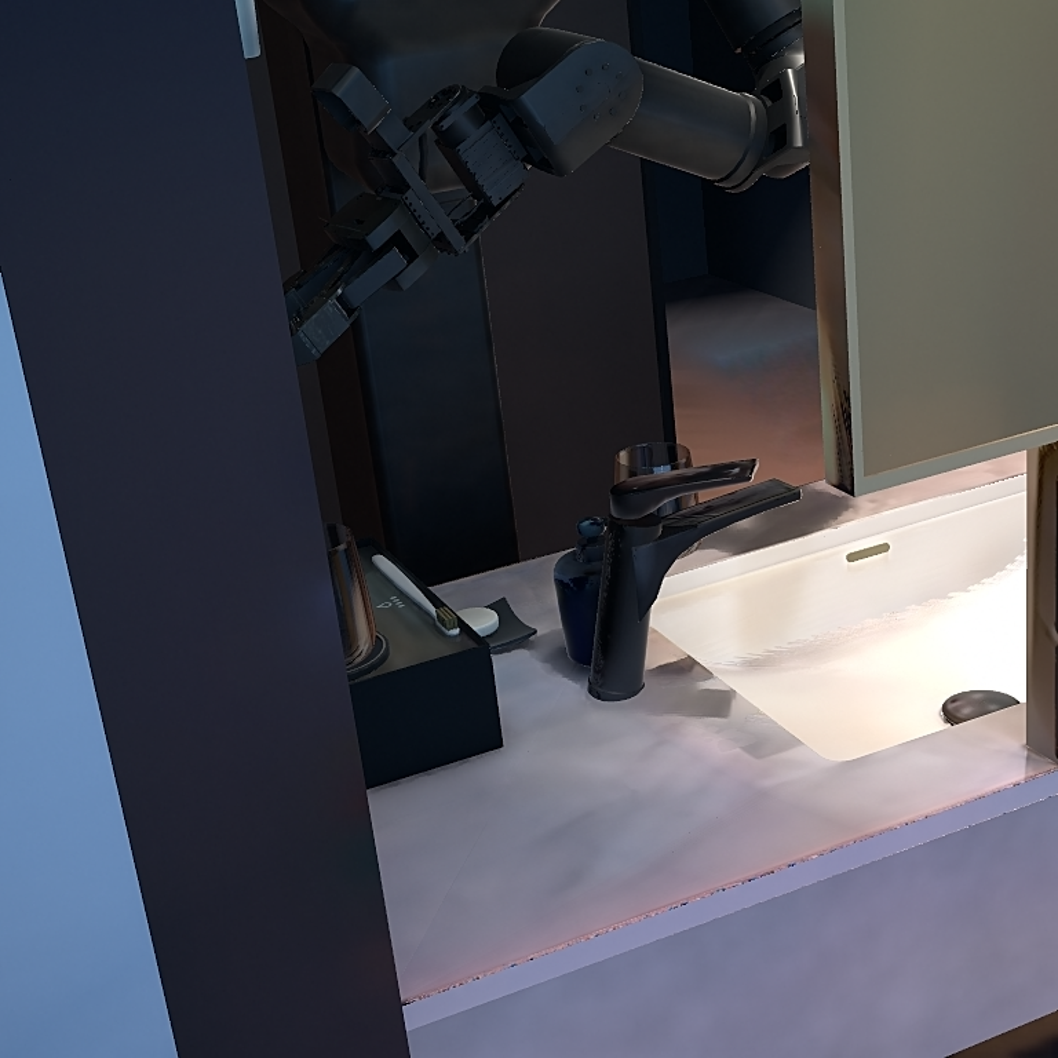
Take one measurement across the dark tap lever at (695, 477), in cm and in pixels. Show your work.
Real span ≈ 11.4 cm
Endpoints: (610, 505), (756, 458)
Span in the image = sqrt((756 - 610)^2 + (505 - 458)^2) = 153 px
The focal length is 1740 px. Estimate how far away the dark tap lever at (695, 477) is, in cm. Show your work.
Depth = focal length * real span / span in the image = 1740 * 11.4 / 153 = 129.6 cm
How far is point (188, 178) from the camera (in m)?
0.81
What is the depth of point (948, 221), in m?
1.02
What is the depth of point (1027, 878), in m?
1.20
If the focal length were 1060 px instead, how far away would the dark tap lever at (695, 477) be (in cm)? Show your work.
Depth = focal length * real span / span in the image = 1060 * 11.4 / 153 = 79.0 cm
